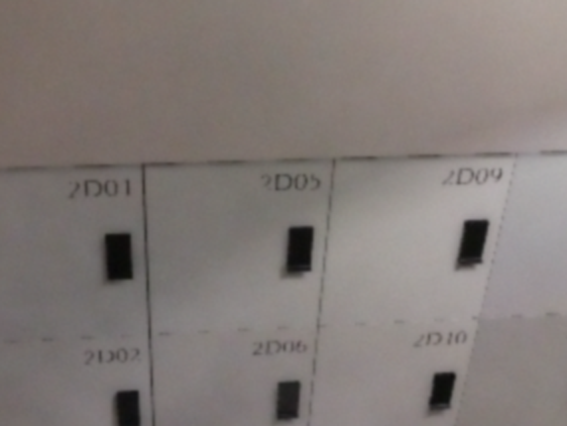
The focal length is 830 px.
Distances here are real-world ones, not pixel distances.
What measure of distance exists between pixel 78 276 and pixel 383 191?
0.662 m

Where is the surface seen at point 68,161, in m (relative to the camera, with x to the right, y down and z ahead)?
(-0.412, -0.099, 1.570)

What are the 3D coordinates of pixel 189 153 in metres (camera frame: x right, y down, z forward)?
(-0.183, -0.115, 1.602)

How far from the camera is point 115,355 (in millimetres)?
1855

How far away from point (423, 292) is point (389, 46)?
23.90 inches

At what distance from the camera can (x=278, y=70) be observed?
1539 mm

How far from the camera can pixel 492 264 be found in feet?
6.171

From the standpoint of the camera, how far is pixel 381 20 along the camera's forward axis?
1.520m

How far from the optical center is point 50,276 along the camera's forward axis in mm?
1717

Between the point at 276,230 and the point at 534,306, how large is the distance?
0.660 meters

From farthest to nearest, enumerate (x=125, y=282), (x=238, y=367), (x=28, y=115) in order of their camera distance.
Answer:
(x=238, y=367) → (x=125, y=282) → (x=28, y=115)

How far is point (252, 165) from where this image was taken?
165.3 cm

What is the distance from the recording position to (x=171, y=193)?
165.7 centimetres

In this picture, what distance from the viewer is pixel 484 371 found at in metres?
2.055

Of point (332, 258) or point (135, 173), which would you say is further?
point (332, 258)

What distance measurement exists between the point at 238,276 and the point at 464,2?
2.359 feet

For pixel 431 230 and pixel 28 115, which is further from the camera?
pixel 431 230

